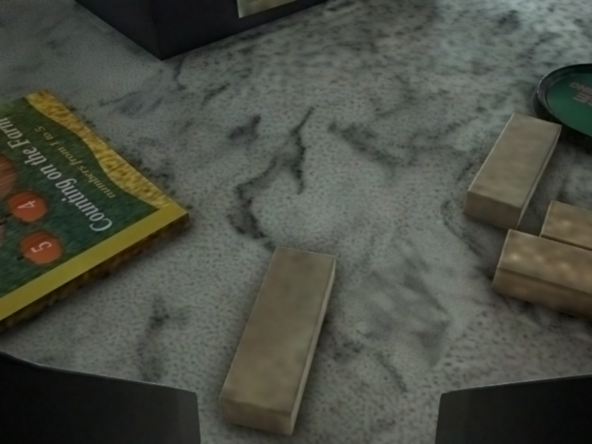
1. Give me the range from the camera to the spot at pixel (439, 441). (Unit: cm) Digits only.
10.7
2. Give me the range from the camera to the spot at pixel (336, 327). (Unit: cm) Digits only.
26.2
3. Give me the range from the camera to the wooden block located at (294, 317). (Unit: cm) Digits only.
24.6
4. Give me the range from the camera to the spot at pixel (190, 380). (Unit: cm) Digits only.
24.4
5. Give me the range from the camera to the spot at pixel (490, 433). (Unit: cm) Digits only.
8.0
6. Give me the range from the camera to the spot at pixel (406, 124). (Unit: cm) Digits only.
36.6
7. How far away does the spot at pixel (490, 122) sit from the point where this was shot, in cm? Digits only.
36.7
8. So how far is the spot at pixel (336, 327) from the spot at pixel (406, 124), in cm? Digits only.
14.9
